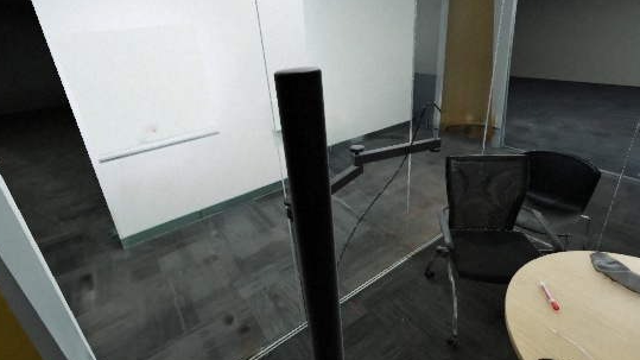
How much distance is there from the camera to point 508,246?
1.77 m

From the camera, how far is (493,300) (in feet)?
6.81

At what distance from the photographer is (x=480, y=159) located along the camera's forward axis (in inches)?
72.33

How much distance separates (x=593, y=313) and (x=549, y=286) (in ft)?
0.46

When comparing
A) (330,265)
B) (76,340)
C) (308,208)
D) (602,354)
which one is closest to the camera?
(308,208)

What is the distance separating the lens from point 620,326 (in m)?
1.04

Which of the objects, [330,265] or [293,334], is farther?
[293,334]

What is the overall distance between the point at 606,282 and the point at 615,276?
41 mm

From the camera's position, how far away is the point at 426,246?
2553mm

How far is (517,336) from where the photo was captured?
3.444 ft

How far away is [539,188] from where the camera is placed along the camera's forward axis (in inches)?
87.11

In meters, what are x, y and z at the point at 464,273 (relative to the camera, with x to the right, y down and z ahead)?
(0.764, 0.479, 1.637)

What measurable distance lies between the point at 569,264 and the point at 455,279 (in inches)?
40.39

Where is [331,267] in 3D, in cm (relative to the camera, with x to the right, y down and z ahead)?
(1.0, 6.2, 23.0)

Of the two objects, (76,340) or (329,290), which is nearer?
(329,290)

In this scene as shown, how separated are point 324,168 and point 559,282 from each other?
144.7 cm

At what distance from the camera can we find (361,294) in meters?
2.22
